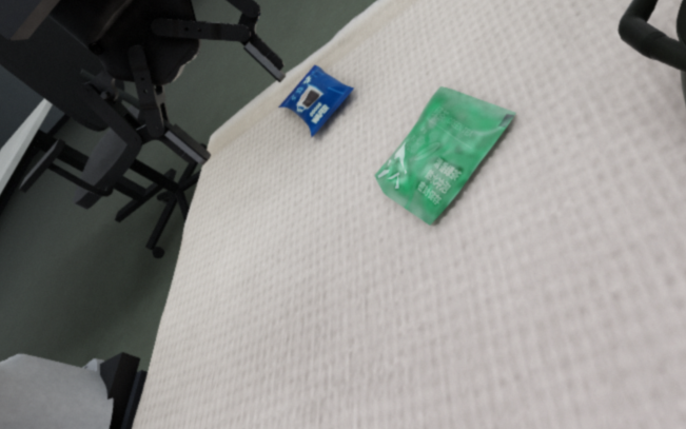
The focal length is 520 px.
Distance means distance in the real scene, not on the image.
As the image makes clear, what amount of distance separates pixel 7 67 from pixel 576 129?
2046mm

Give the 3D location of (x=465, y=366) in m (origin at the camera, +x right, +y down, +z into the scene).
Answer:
(0.066, 0.081, 0.281)

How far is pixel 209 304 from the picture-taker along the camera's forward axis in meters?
0.51

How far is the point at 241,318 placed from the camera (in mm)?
458

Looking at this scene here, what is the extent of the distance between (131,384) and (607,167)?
485mm

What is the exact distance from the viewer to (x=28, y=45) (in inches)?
76.55

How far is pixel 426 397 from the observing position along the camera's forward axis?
0.29m

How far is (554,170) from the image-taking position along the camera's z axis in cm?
30.0

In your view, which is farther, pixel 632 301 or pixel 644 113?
pixel 644 113

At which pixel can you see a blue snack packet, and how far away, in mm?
(318, 89), 539 mm

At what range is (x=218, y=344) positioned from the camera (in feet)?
1.52

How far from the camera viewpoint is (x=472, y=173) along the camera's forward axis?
346 millimetres

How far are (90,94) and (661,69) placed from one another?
384 millimetres

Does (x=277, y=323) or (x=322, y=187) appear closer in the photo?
(x=277, y=323)

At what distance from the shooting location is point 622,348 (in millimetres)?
229

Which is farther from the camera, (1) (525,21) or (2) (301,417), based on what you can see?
(1) (525,21)

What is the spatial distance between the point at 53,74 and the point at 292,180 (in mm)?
1852

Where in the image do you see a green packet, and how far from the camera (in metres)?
[412,174], 0.376 metres

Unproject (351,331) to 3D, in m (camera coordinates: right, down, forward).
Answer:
(0.006, 0.079, 0.355)
